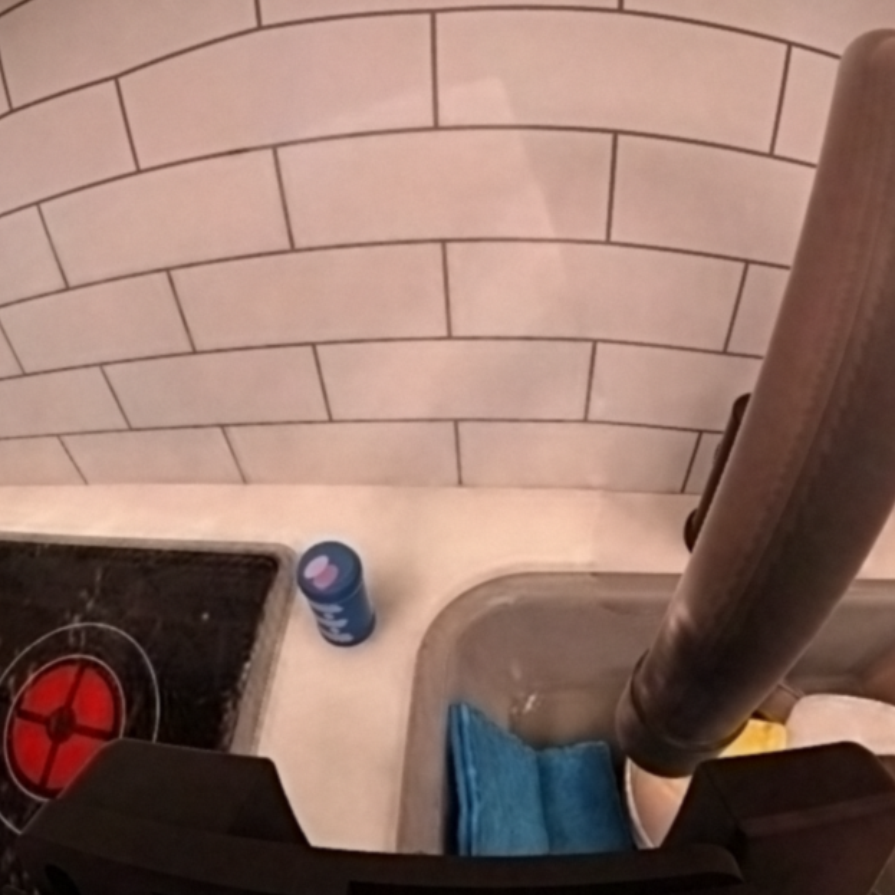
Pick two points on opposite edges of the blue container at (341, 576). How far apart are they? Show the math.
Real size ≈ 2.0 cm
Edges: (308, 603), (366, 584)
Apparent size = √((366 - 308)² + (603 - 584)²) = 61 px
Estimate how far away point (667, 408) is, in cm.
21.5
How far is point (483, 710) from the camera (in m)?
0.22
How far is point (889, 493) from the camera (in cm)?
5.2
